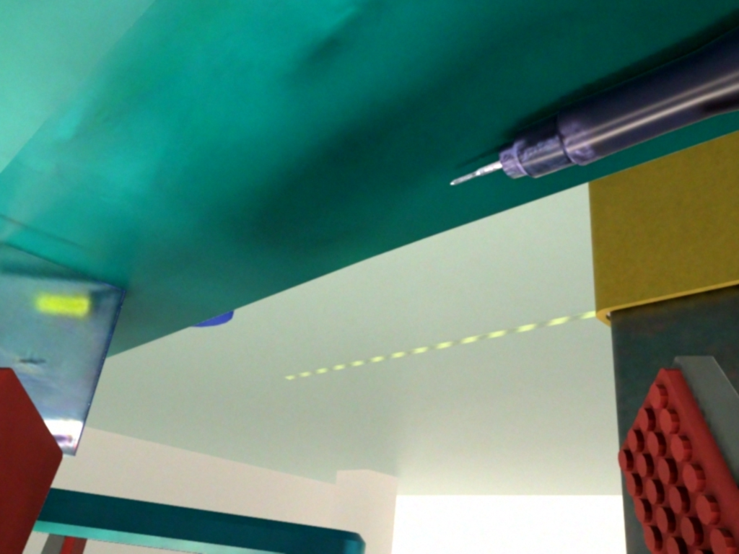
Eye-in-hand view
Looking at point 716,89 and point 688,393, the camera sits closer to point 688,393.
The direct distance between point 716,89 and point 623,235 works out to 9.9 inches.
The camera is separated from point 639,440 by 3.3 inches.
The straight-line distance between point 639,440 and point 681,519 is 0.5 inches.
